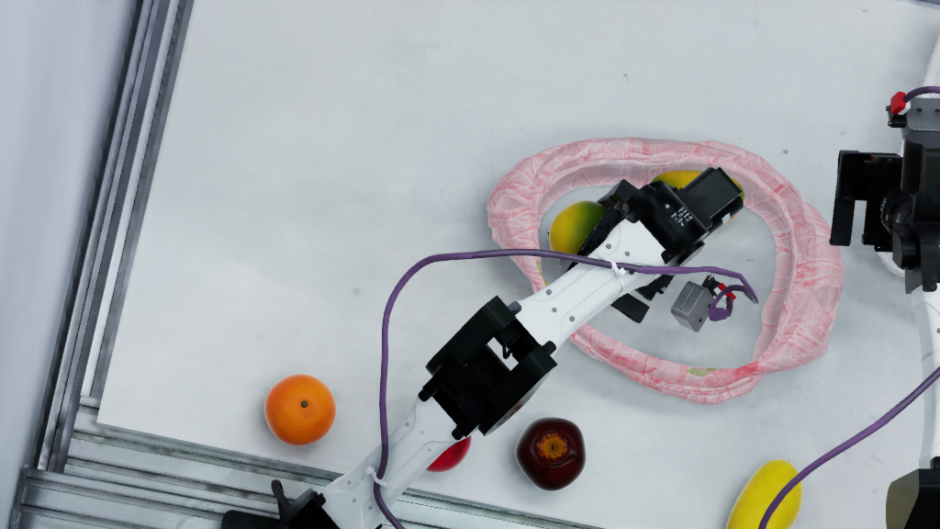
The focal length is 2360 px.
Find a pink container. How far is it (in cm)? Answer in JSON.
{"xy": [513, 208], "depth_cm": 268.2}
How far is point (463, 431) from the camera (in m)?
2.318
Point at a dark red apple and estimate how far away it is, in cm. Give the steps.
Position in the image: (542, 463)
Opposite edges: (527, 426), (578, 477)
Apparent size = √((578 − 527)² + (477 − 426)²) = 72 px
Physical size ≈ 7.9 cm
Depth = focal length × physical size ÷ apparent size = 2360 × 7.9 ÷ 72 = 258.9 cm
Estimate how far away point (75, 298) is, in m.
2.688
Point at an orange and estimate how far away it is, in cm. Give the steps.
Position in the image: (304, 410)
Opposite edges: (284, 378), (316, 441)
Apparent size = √((316 − 284)² + (441 − 378)²) = 71 px
Physical size ≈ 7.7 cm
Depth = focal length × physical size ÷ apparent size = 2360 × 7.7 ÷ 71 = 255.9 cm
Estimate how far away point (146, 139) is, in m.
2.714
